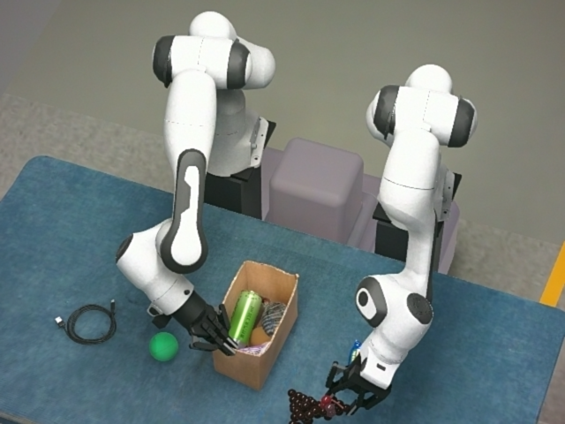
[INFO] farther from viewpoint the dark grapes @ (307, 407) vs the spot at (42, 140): the spot at (42, 140)
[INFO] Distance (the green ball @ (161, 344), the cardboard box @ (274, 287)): 0.29 m
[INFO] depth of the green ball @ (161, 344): 3.61 m
